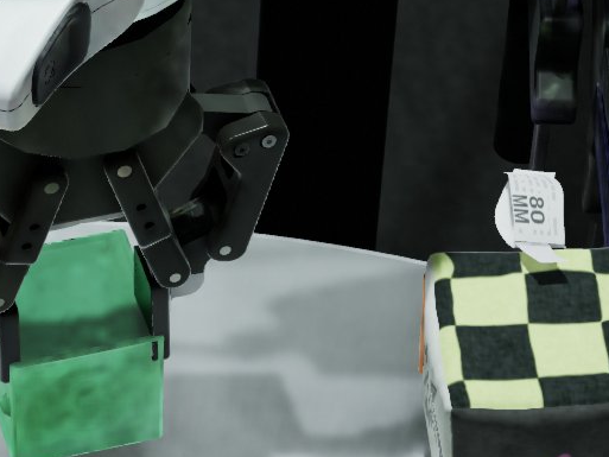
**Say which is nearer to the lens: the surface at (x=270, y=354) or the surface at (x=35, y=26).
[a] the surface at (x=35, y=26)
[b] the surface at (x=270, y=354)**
[a]

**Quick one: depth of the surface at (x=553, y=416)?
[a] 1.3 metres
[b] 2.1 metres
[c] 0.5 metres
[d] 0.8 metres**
[a]

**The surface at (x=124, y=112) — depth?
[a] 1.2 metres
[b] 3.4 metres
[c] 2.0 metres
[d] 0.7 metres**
[a]

